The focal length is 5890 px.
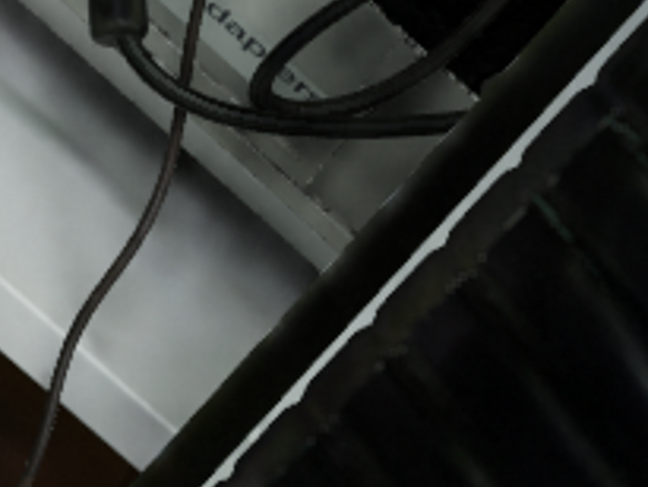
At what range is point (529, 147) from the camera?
139.7cm

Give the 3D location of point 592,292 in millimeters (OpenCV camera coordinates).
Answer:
(63, 12, 1390)

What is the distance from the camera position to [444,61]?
150.6 cm

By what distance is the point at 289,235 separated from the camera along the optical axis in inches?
62.30

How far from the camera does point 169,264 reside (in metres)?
1.544

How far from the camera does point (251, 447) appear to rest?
144.3 cm

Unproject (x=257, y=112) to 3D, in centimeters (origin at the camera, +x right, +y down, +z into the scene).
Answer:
(-1.7, -3.3, 147.9)

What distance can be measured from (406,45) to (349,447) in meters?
0.133

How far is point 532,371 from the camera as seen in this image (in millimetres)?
1400

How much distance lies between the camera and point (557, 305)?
4.578ft

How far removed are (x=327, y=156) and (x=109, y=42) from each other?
0.079 metres

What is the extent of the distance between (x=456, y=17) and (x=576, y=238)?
17.9 centimetres

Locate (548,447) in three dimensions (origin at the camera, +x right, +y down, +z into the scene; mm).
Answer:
(53, 48, 1399)

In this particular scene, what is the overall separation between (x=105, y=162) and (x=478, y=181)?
0.203 meters

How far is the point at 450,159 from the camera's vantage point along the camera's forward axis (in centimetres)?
138.5

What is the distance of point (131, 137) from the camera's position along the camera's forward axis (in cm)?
158.1
